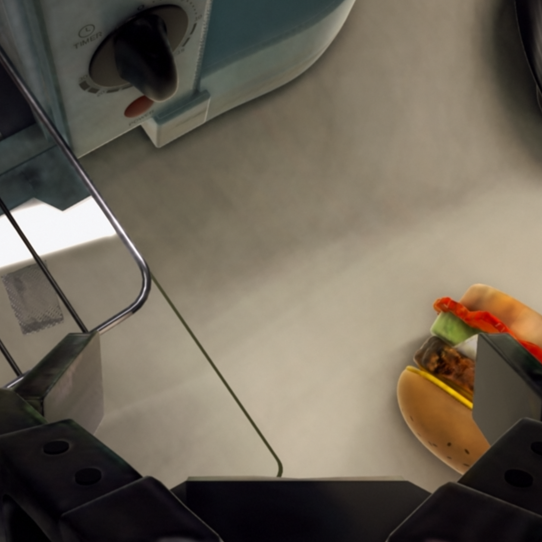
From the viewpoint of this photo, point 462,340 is 24cm away.
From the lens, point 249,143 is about 30cm away.
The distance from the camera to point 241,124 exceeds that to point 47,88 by 10cm.
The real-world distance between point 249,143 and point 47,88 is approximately 11cm.
